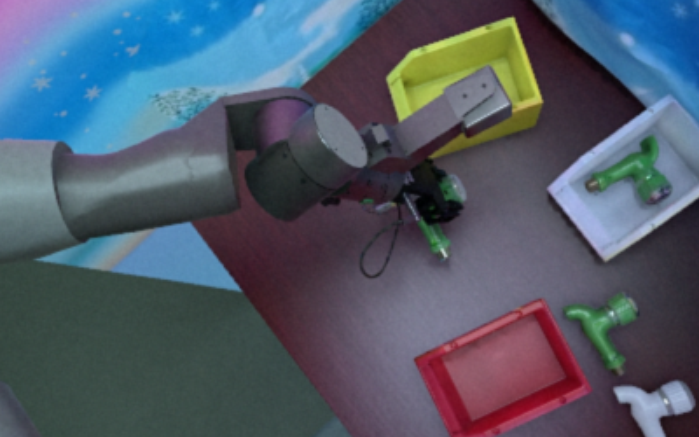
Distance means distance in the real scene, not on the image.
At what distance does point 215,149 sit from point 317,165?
72 millimetres

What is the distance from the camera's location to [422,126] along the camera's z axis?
48.1cm

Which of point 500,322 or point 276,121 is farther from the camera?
point 500,322

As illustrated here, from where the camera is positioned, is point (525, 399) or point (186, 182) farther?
point (525, 399)

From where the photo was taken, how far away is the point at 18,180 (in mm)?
375

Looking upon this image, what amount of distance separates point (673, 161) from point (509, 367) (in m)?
0.352

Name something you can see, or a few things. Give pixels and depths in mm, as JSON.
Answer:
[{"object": "green faucet", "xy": [649, 184], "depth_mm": 652}, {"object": "red bin", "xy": [518, 343], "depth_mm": 683}]

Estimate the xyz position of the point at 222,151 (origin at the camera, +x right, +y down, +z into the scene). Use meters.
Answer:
(-0.089, -0.047, 0.402)

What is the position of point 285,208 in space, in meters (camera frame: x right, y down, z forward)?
(-0.049, -0.007, 0.434)

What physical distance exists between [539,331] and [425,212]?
242 mm

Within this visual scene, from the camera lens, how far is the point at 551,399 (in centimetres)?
59.3

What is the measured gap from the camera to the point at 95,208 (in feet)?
1.273

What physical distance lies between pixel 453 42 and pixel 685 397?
52.7cm

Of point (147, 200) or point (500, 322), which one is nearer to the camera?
point (147, 200)

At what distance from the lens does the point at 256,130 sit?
0.437m

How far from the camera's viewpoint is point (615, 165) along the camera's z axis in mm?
679

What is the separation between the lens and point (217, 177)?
15.68 inches

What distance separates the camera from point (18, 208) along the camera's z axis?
0.374 m
